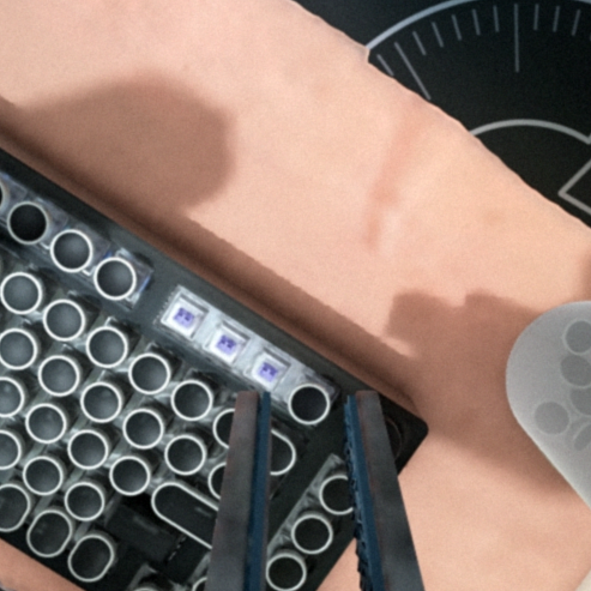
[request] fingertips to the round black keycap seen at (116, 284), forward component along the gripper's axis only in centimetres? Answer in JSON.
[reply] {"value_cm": 6.0}
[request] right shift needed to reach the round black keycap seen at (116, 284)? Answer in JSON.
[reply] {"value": false}
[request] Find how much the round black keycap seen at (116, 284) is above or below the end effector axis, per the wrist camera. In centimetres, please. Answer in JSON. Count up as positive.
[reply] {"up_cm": 0.8}
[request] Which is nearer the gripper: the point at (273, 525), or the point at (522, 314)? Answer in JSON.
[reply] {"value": "point at (273, 525)"}
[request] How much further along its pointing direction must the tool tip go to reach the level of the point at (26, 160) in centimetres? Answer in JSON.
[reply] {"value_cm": 9.6}
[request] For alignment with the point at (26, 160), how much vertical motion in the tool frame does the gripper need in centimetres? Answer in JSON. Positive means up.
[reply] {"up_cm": 4.4}
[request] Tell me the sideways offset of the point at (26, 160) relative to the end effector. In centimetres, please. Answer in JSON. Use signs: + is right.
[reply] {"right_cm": -11.1}
